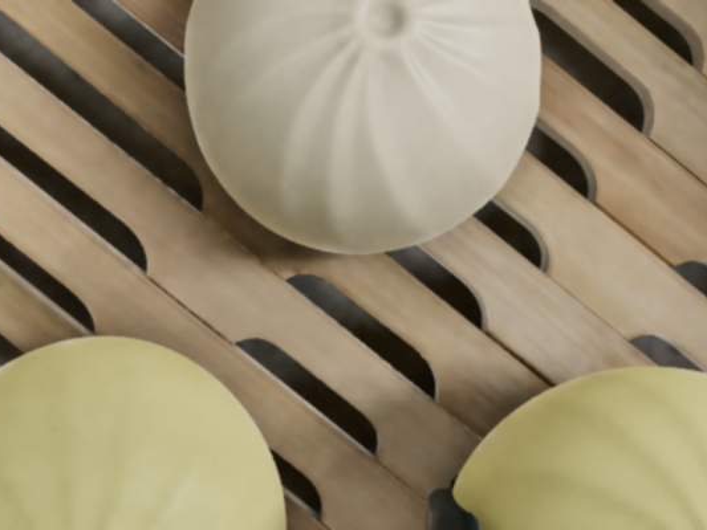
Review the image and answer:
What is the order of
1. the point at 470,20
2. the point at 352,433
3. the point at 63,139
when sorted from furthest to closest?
the point at 352,433 > the point at 63,139 > the point at 470,20

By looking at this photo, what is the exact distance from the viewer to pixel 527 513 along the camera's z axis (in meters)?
0.100

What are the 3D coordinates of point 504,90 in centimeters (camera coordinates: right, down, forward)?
(1.9, -2.2, 10.6)

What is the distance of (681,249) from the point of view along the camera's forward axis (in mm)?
142

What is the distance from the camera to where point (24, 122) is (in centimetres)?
13.7

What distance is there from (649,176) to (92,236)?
0.093m

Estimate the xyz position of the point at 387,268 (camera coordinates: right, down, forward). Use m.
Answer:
(0.006, 0.001, 0.139)

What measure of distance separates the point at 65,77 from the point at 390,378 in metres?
0.088

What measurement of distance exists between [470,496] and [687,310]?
0.057 meters

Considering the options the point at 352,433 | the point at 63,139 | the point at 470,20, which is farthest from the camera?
the point at 352,433

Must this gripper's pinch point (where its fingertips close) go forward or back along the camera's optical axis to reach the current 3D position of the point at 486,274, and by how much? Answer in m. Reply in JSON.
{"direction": "forward", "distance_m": 0.020}

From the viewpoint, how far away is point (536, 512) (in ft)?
0.327

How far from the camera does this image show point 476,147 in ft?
0.351

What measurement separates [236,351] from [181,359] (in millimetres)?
18

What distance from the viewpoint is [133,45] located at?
6.48 inches

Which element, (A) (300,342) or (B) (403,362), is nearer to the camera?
(A) (300,342)

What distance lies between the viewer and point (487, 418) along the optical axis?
140mm

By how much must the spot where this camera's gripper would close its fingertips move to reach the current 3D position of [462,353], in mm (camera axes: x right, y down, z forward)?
(-21, -25, 20)

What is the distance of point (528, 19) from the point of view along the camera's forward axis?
0.366ft

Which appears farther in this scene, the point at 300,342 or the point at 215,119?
the point at 300,342

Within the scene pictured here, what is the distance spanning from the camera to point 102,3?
0.164 metres

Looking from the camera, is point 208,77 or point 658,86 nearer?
point 208,77

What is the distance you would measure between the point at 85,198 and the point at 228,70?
0.232 ft

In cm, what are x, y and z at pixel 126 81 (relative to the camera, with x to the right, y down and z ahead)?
(-3.7, -3.0, 13.7)

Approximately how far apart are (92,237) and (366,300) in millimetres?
47

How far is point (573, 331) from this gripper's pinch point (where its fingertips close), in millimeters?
35
